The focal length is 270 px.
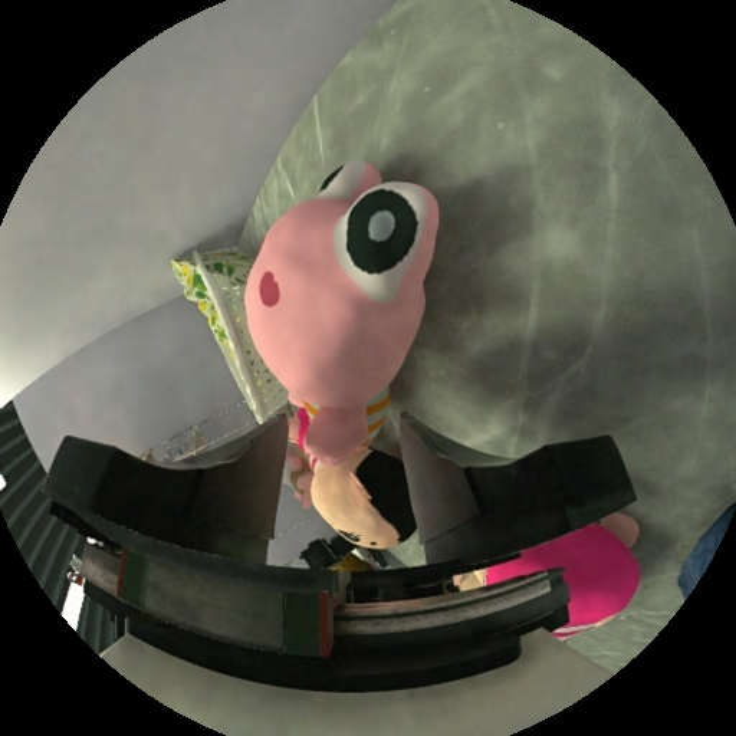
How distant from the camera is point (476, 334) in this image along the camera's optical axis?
0.428ft

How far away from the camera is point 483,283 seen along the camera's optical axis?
4.50 inches

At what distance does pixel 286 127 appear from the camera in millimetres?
157

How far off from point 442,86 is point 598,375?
14.4 cm

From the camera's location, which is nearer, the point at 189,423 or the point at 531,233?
the point at 531,233

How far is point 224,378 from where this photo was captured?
2.302 feet

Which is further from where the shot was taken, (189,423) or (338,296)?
(189,423)

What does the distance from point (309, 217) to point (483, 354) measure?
105 millimetres

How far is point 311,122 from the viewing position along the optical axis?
0.145m

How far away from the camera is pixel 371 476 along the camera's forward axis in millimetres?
206

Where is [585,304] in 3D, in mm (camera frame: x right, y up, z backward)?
(83, 24, -79)

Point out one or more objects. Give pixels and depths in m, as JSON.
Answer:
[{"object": "pink stuffed toy", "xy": [351, 239], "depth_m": 0.085}]

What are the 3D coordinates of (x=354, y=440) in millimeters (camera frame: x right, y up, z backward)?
(-7, -37, -135)

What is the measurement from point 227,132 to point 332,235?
170 mm

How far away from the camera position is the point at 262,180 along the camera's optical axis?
0.786 ft

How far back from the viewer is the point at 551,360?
0.331ft

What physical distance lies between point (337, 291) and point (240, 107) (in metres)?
0.174
